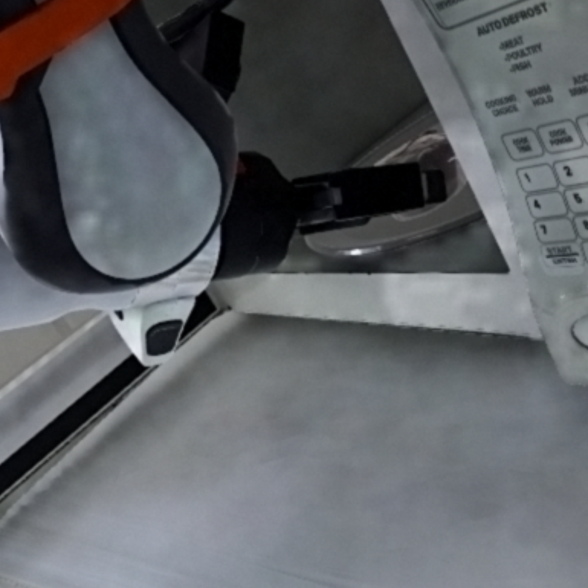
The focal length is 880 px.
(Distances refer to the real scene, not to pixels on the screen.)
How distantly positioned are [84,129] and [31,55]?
0.030 m

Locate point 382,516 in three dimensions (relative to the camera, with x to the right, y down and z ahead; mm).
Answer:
(43, 108, 423)

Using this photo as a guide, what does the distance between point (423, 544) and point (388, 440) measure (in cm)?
9.7

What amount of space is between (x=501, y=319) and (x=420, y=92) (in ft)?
1.402

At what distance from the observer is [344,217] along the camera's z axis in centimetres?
49.8

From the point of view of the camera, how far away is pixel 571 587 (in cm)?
32.4

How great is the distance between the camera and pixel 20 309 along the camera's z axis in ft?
1.398

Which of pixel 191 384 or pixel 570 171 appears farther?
pixel 191 384

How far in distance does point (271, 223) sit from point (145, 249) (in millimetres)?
181

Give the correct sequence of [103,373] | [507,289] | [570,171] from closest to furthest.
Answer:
[570,171], [507,289], [103,373]

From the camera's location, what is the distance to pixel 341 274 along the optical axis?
582 mm

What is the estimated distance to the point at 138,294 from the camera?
46.6cm

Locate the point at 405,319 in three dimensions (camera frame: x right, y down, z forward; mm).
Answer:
(70, 17, 556)

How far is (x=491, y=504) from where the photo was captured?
389 millimetres

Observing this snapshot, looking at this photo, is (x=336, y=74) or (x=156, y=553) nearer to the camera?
(x=156, y=553)

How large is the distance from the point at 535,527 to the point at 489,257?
0.166m

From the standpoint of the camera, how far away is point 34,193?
308mm

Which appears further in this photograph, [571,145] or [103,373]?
[103,373]

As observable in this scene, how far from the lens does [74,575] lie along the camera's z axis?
0.534 m

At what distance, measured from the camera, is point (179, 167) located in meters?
0.324

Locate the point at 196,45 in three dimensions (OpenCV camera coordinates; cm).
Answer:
(-5.1, -12.9, 47.2)

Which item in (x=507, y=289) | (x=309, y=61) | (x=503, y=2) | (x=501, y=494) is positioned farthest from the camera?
(x=309, y=61)

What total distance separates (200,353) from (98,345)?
9.6 cm
